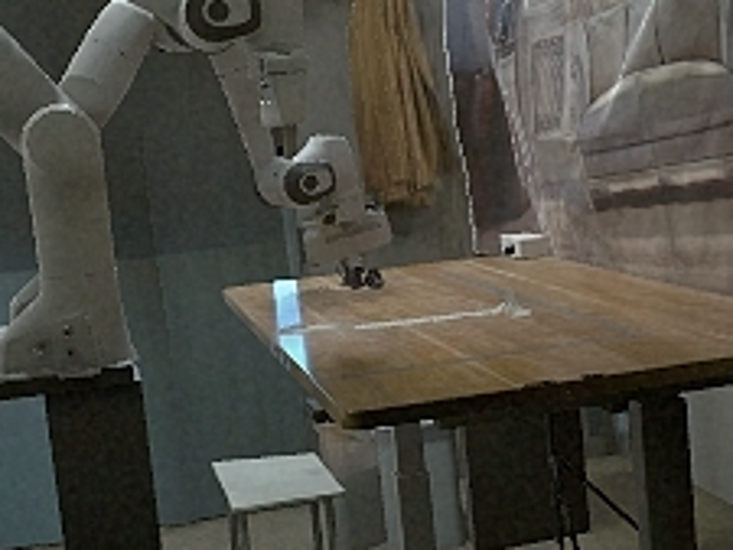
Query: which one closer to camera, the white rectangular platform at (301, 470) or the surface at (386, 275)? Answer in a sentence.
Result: When the white rectangular platform at (301, 470) and the surface at (386, 275) are compared by distance to the camera, the closer is the surface at (386, 275).
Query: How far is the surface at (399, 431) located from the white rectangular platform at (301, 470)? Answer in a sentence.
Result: The distance of the surface at (399, 431) from the white rectangular platform at (301, 470) is about 0.53 metres.
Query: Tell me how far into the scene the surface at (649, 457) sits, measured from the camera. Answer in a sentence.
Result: Measured from the camera, the surface at (649, 457) is 1.71 metres away.
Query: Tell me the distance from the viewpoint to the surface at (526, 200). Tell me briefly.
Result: The depth of the surface at (526, 200) is 3.19 metres.
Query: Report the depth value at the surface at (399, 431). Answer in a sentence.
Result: From the lens, the surface at (399, 431) is about 3.10 metres away.
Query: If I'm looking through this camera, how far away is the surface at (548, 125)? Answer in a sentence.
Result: The camera sees the surface at (548, 125) at a depth of 2.80 metres.
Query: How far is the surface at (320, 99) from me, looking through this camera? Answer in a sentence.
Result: The surface at (320, 99) appears at a camera distance of 4.26 metres.
